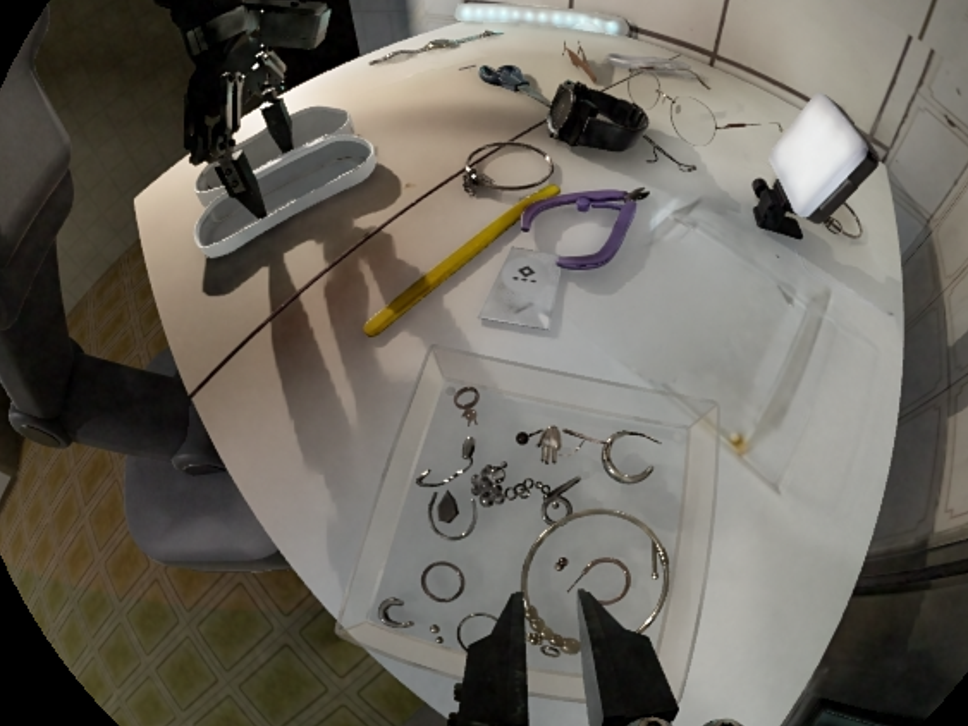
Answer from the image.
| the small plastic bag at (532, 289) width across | 1.4 inches. |
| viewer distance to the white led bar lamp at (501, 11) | 20.5 inches. |
